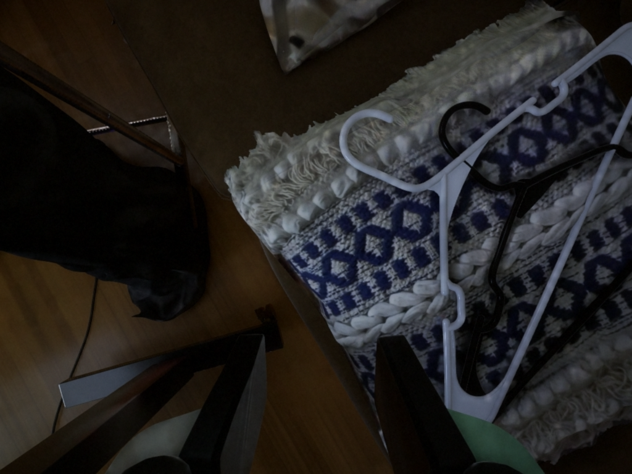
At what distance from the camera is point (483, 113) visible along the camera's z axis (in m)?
0.267

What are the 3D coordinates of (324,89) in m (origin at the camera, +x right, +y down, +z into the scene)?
(0.013, -0.223, 0.435)

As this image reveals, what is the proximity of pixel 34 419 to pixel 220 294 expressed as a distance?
68.9 centimetres

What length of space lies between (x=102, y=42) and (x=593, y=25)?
49.60 inches

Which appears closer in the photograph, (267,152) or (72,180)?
(267,152)

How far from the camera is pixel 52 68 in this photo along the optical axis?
36.92 inches

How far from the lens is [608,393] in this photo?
278 millimetres

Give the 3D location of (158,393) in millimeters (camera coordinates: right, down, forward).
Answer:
(-339, 336, 620)

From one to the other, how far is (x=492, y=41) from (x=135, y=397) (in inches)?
31.18

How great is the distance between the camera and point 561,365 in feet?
0.905

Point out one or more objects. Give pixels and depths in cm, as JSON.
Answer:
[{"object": "white coat hanger", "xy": [458, 399], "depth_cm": 26.2}, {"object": "black coat hanger", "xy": [540, 184], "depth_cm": 26.6}]

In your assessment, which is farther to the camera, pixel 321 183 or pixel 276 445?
pixel 276 445

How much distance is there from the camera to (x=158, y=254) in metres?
0.635

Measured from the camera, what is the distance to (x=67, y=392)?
782 mm

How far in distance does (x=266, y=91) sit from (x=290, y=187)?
0.737ft

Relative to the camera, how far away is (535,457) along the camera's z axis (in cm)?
27.9

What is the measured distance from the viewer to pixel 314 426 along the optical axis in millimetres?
885

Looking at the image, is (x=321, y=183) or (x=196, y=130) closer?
(x=321, y=183)
